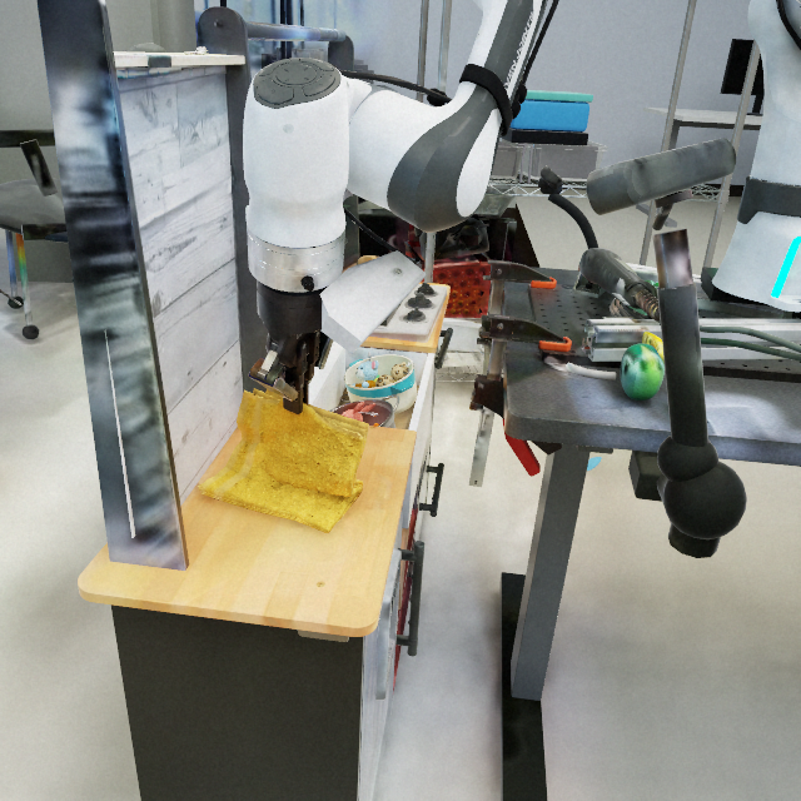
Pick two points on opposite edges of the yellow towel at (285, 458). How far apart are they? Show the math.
Real size ≈ 16.1 cm
Endpoints: (239, 443), (362, 485)
Size in the image = √((362 - 239)² + (485 - 443)²) = 130 px
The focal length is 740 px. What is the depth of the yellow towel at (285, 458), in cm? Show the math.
Depth = focal length × real size / size in the image = 740 × 16.1 / 130 = 91.6 cm
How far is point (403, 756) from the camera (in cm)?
122.6
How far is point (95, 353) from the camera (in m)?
0.651
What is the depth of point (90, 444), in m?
2.083
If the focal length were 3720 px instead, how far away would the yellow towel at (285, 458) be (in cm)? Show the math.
Depth = focal length × real size / size in the image = 3720 × 16.1 / 130 = 460.7 cm
